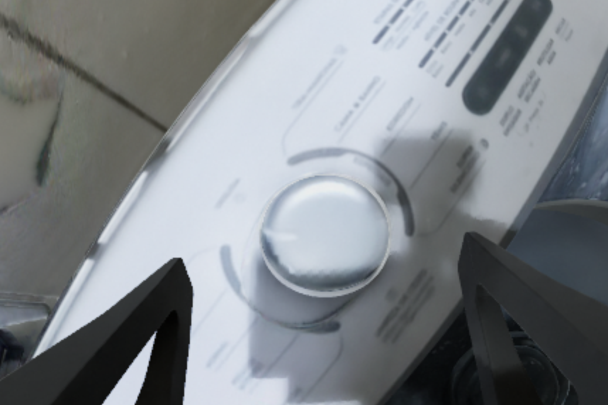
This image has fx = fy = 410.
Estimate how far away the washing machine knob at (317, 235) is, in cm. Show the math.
True size ≈ 5.6 cm
Edge pixels: (259, 235), (392, 235)
Size in pixels = 392 − 259 = 133 px
Distance = focal length × true size ÷ size in pixels = 410 × 5.6 ÷ 133 = 17.3 cm
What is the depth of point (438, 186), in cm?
19.4
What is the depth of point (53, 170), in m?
0.235
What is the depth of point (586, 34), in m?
0.195
